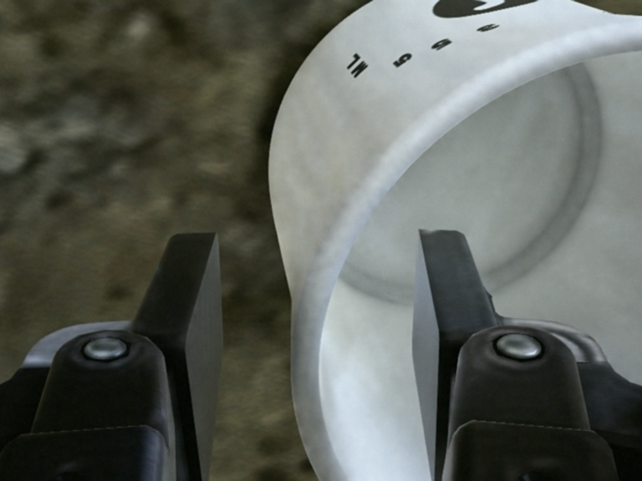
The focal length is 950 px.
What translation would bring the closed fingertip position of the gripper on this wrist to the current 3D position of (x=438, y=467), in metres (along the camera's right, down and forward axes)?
(0.014, 0.019, -0.033)

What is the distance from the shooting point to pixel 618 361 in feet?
0.630

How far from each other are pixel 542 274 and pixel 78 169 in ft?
0.357

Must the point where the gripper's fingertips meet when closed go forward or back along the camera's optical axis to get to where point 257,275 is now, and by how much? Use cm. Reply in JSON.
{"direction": "forward", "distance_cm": 8.3}

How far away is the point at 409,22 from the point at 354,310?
0.228 feet

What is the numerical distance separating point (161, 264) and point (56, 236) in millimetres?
95

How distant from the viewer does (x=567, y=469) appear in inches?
2.68

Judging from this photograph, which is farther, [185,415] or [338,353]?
[338,353]

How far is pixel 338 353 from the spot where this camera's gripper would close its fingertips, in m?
0.036

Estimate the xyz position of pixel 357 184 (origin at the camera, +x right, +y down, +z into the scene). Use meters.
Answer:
(0.005, -0.007, 0.123)

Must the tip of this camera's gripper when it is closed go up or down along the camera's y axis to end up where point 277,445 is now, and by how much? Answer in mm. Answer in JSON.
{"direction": "down", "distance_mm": 46}

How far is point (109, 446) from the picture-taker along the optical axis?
0.071 m

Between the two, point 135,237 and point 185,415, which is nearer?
point 185,415

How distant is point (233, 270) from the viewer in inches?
8.81

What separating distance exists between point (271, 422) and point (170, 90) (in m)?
0.090

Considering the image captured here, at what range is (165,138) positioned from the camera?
208 millimetres

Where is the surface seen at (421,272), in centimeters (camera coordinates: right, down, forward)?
(1.4, 0.4, 13.0)

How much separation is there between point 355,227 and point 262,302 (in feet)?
0.354

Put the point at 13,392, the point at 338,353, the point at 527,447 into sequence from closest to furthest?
the point at 527,447 → the point at 13,392 → the point at 338,353

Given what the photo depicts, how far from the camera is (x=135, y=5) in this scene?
19.5 cm

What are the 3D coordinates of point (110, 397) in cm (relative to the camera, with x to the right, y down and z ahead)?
(-1.9, 1.4, 8.7)

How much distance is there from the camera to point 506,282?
9.00 inches

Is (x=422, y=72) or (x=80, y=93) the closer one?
(x=422, y=72)

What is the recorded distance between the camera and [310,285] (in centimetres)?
12.7

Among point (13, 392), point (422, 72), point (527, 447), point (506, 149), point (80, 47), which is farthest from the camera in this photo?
point (506, 149)

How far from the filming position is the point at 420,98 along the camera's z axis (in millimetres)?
127

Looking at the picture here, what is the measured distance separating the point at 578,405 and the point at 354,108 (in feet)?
0.252
